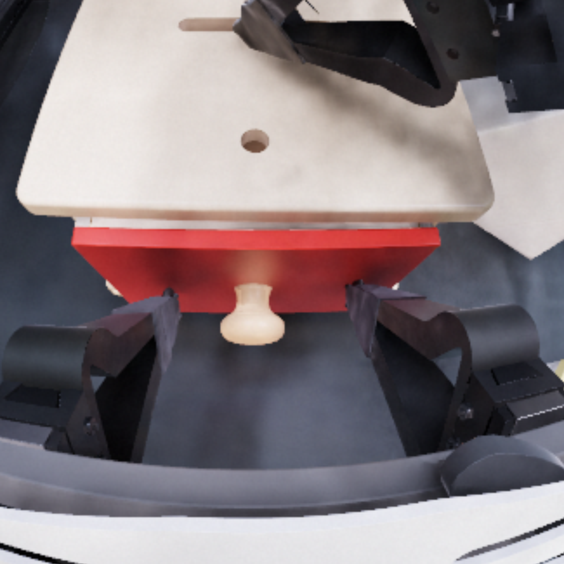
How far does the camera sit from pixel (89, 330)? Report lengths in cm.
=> 8.6cm
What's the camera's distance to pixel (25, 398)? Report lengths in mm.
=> 75mm
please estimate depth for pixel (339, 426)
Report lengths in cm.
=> 20.5cm
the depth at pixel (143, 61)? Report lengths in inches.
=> 4.9in
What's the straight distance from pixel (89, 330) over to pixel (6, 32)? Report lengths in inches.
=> 12.5in
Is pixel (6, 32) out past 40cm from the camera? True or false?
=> false
